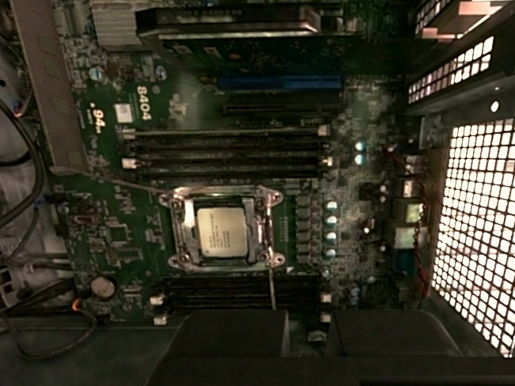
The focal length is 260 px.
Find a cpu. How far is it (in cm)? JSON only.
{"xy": [225, 231], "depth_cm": 21.5}
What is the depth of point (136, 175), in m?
0.197
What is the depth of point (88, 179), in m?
0.211
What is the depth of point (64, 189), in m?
0.214
